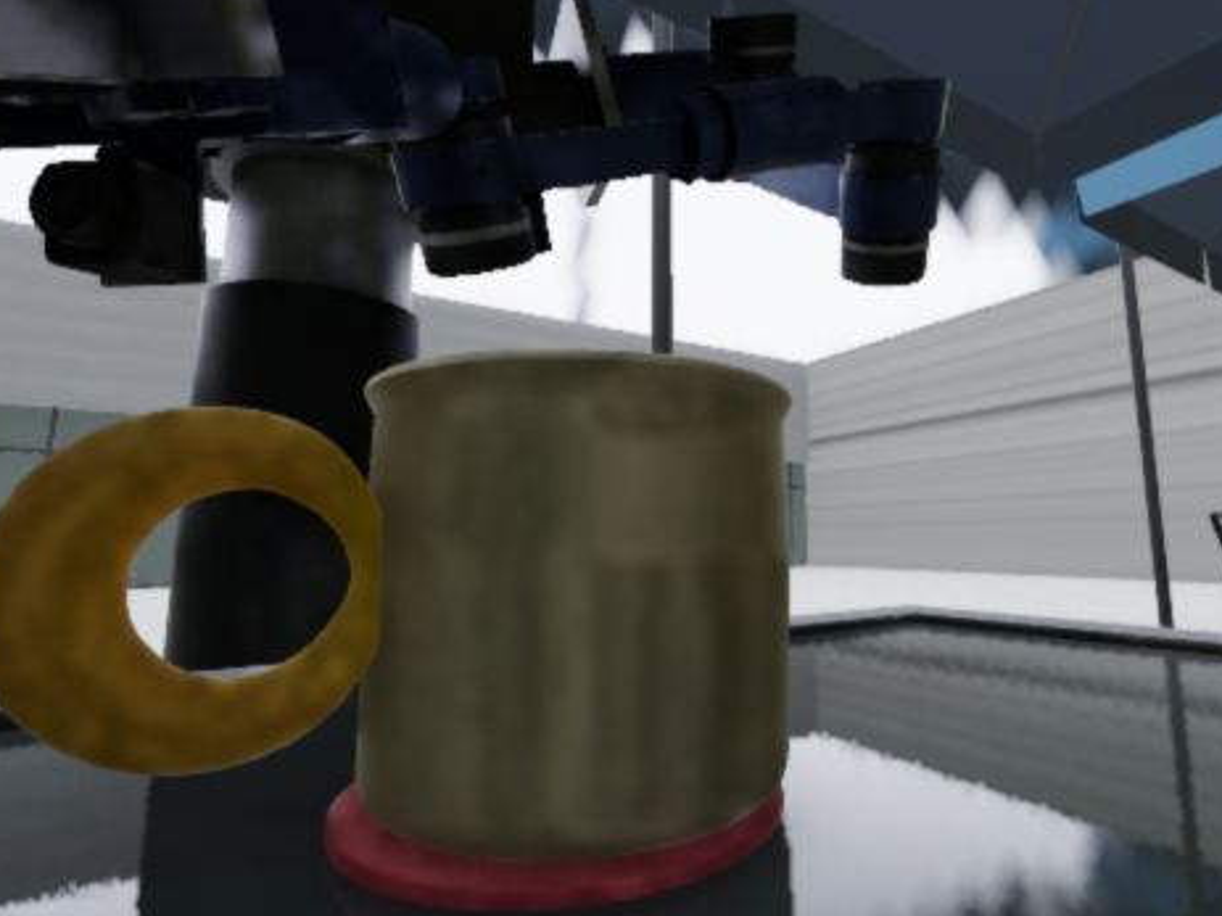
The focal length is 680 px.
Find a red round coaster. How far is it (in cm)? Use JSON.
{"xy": [347, 824], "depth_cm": 11.9}
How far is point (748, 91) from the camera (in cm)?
44.3
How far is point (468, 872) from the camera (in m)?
0.102
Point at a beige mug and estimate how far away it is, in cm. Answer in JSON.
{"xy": [637, 595], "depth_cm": 10.8}
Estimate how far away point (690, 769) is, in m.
0.109
